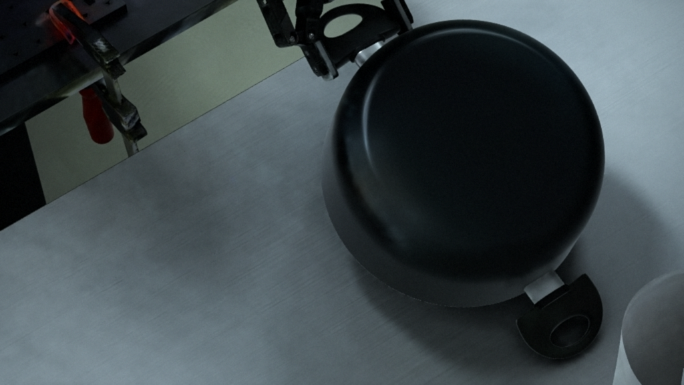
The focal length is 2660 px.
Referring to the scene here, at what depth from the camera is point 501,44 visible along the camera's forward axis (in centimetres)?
230.8

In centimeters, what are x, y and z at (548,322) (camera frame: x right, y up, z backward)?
(18.1, -11.3, -232.5)

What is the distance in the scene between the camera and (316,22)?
2357mm

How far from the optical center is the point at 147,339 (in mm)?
2369

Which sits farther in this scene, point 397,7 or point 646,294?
point 397,7

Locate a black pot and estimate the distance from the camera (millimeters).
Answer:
(496, 144), 2275 millimeters

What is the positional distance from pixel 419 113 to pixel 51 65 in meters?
0.41

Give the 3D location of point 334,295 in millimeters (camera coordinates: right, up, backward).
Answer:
(-7, -92, -2386)

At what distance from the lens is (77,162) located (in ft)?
11.84

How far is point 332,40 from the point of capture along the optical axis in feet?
7.83

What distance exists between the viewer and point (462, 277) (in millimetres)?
2263

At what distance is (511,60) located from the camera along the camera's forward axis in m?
2.30

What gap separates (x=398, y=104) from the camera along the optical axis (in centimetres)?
227.4

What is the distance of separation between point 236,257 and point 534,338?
288mm

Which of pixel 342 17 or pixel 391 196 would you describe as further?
pixel 342 17

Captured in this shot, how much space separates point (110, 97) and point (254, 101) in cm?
13.7

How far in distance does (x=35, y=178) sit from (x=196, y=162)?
282 millimetres

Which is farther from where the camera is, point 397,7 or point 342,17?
point 342,17
